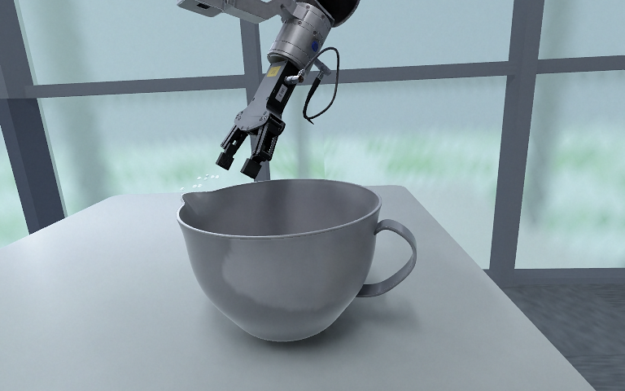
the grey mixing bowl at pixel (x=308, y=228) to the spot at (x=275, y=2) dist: 28cm.
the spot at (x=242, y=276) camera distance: 29cm.
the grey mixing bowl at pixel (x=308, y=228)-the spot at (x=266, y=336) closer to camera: The spot at (x=266, y=336).
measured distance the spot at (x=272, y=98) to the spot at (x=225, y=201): 14cm.
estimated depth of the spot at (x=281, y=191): 47cm.
